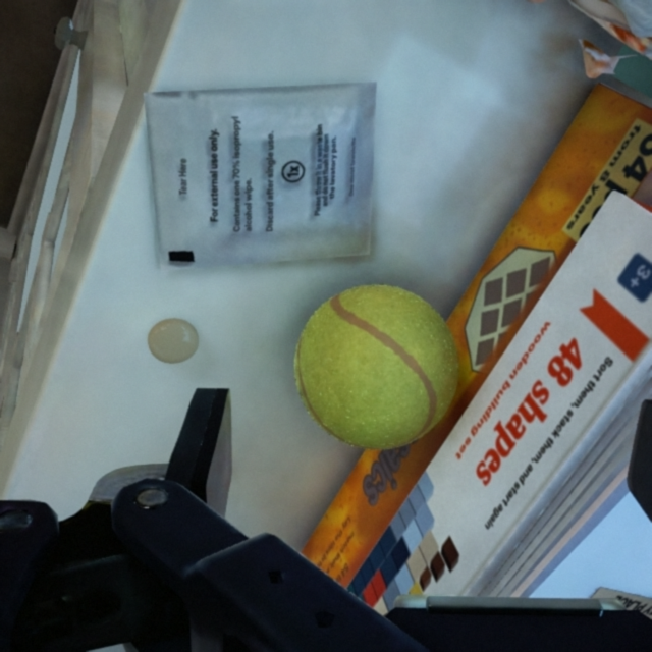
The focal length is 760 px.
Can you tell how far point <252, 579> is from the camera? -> 90 mm
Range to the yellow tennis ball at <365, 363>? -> 262 mm
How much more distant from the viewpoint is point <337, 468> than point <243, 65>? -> 109 mm
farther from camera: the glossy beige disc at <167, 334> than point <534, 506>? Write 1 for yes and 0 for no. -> 1
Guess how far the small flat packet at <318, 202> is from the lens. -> 281 mm
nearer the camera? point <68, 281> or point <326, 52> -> Point <326, 52>
